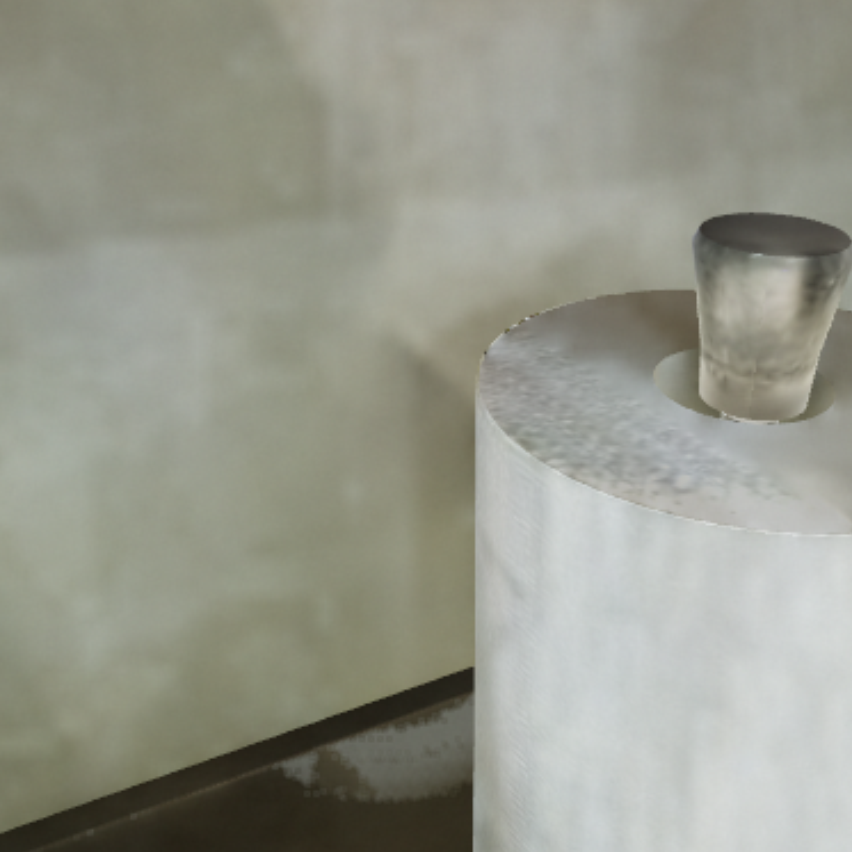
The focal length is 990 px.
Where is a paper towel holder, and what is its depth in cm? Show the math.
Location: (782, 320)
Endpoints: (699, 318), (833, 318)
Span in the image = 833 - 699 = 134 px
Actual span ~ 3.0 cm
Depth = focal length * actual span / span in the image = 990 * 3.0 / 134 = 22.2 cm
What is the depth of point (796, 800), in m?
0.204
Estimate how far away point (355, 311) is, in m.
0.341
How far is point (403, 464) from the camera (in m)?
0.374
